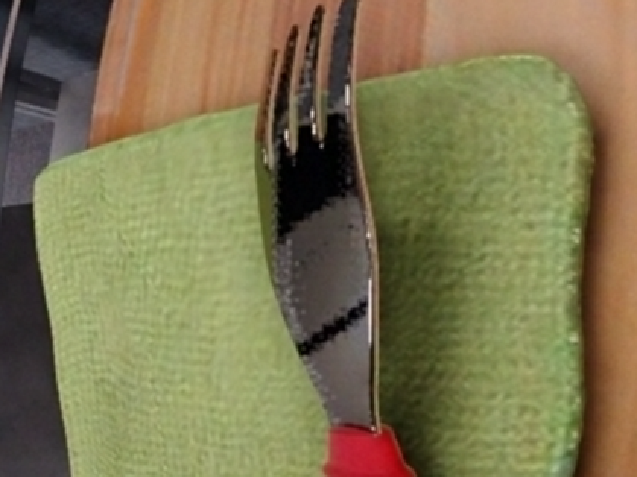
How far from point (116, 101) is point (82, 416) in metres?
0.068

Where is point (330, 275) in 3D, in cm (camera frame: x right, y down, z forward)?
(0.1, 0.4, 7.3)

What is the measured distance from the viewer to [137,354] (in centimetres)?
10.9

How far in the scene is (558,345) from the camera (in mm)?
75

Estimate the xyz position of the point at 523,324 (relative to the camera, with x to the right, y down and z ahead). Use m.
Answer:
(0.027, 0.011, 0.077)

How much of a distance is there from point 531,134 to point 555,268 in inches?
0.72

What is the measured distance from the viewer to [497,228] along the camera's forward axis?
3.17 inches

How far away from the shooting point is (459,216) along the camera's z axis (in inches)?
3.28

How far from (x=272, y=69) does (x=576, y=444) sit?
0.068 m

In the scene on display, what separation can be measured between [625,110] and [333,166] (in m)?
0.045

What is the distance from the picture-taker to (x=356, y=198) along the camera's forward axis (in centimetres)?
6.8

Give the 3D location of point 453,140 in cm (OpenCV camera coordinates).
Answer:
(1.8, -1.4, 8.5)

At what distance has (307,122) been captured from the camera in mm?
75

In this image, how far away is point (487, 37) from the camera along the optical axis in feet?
0.306

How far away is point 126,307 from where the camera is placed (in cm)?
11.1

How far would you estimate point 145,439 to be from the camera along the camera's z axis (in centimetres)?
10.6
